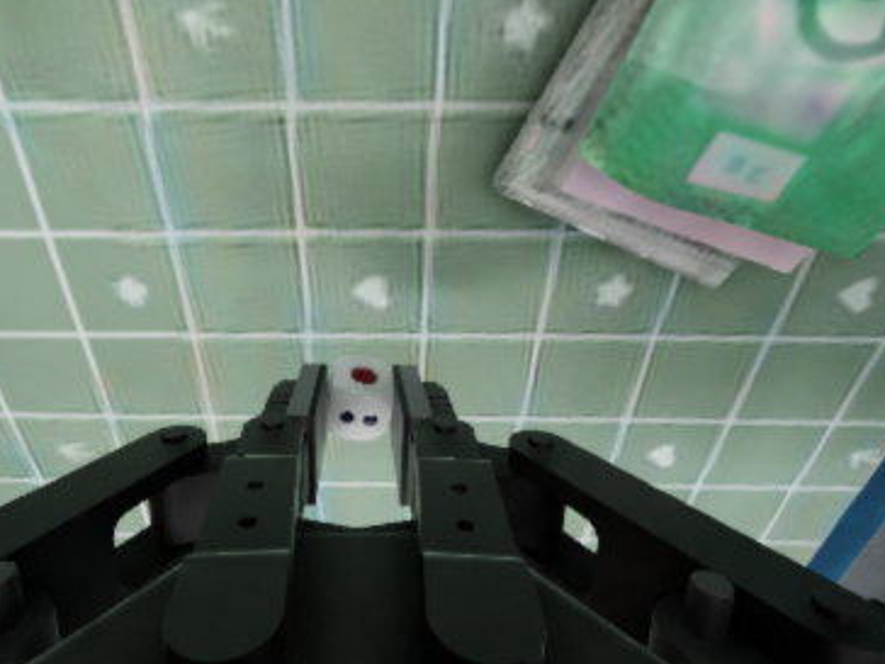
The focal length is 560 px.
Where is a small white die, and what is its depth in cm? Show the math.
Location: (353, 383)
Opposite edges: (359, 355), (359, 439)
Apparent size = 439 - 355 = 84 px
Actual size: about 2.3 cm
Depth = focal length * actual size / apparent size = 560 * 2.3 / 84 = 15.3 cm
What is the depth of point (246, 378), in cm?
25.2
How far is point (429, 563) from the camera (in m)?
0.06
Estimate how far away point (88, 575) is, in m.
0.09
